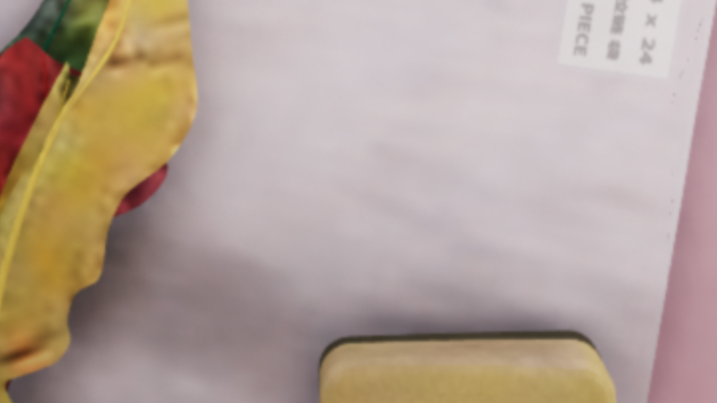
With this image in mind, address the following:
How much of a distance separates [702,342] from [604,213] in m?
0.044

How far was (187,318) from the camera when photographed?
1.035 ft

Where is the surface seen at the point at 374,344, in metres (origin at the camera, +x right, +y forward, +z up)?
(0.004, 0.302, -0.035)

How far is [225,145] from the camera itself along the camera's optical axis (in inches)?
12.15

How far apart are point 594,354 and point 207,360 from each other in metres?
0.098

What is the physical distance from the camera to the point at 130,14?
280 mm

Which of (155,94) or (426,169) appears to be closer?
(155,94)

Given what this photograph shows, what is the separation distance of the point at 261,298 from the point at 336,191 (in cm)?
3.3

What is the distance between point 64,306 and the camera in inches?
11.61

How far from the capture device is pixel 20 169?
0.934 ft

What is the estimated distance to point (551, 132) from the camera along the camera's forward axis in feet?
1.002

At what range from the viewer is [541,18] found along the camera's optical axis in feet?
0.988

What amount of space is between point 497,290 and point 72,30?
12.1 cm

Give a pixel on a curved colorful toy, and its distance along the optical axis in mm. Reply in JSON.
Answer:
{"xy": [48, 157], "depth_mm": 280}

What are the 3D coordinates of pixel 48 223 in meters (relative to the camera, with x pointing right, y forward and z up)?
(-0.071, 0.285, -0.005)

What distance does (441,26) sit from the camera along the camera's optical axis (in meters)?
0.303
